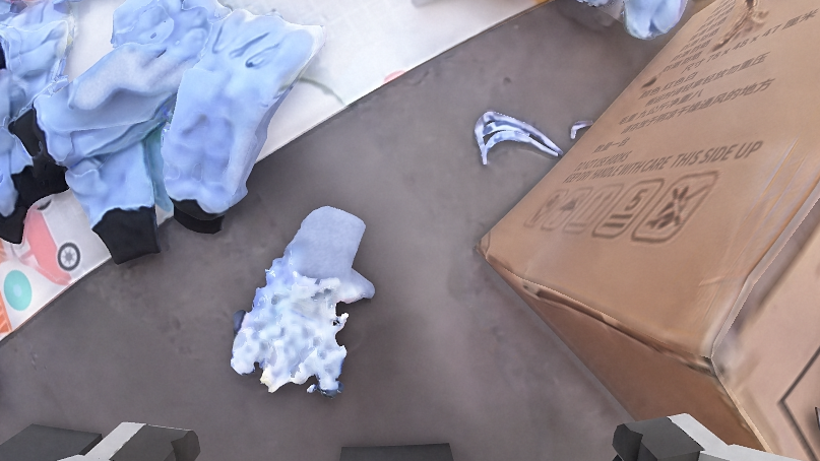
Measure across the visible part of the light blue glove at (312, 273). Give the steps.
Physical size: about 22.0 cm
Edges: (276, 389), (334, 208)
Size in the image = sqrt((334 - 276)^2 + (389 - 208)^2) = 190 px
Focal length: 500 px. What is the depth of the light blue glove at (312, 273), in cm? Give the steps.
Distance = focal length * physical size / size in the image = 500 * 22.0 / 190 = 57.9 cm
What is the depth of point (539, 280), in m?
0.328
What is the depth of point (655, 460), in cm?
6.8
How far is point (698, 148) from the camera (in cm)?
27.1
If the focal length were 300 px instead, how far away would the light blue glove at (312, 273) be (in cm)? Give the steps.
Distance = focal length * physical size / size in the image = 300 * 22.0 / 190 = 34.7 cm
